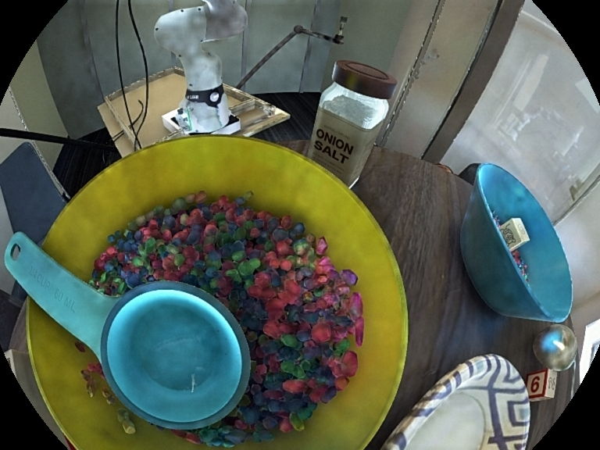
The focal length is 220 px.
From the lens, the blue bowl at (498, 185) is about 18 centimeters away.
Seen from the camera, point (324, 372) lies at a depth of 8 centimeters.
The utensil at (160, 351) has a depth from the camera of 8 centimeters.
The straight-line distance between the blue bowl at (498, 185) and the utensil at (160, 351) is 33 centimeters.
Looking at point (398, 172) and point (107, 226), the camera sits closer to point (107, 226).
